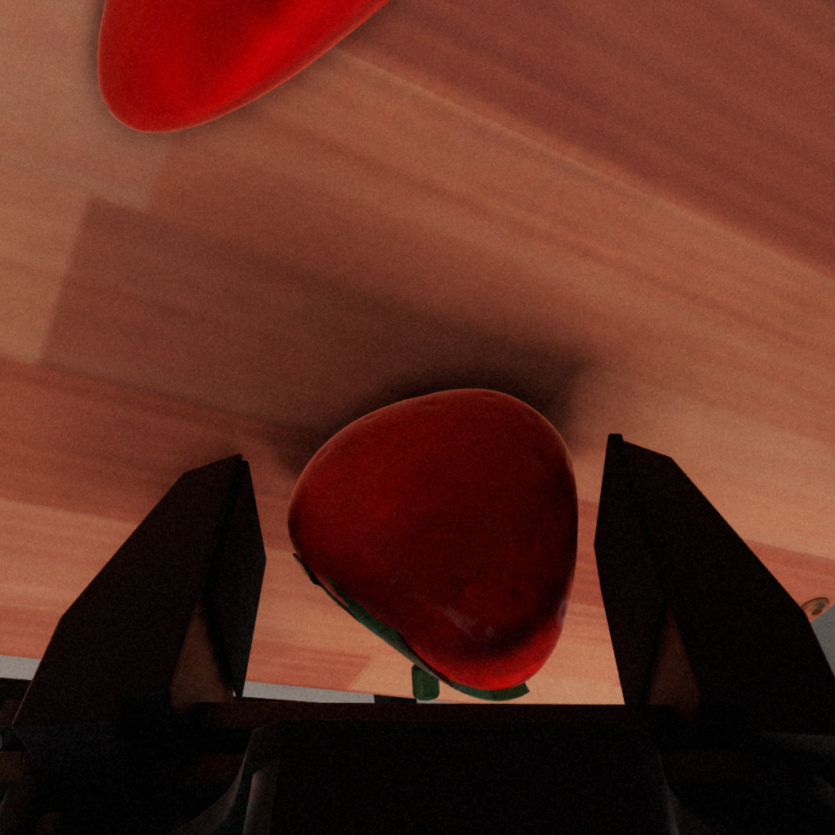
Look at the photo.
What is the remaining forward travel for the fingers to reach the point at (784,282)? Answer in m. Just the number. 0.021
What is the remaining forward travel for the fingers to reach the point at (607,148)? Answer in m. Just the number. 0.013
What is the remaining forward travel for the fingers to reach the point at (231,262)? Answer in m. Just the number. 0.006
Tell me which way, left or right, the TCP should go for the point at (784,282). right
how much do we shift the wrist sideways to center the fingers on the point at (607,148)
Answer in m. 0.023 to the right
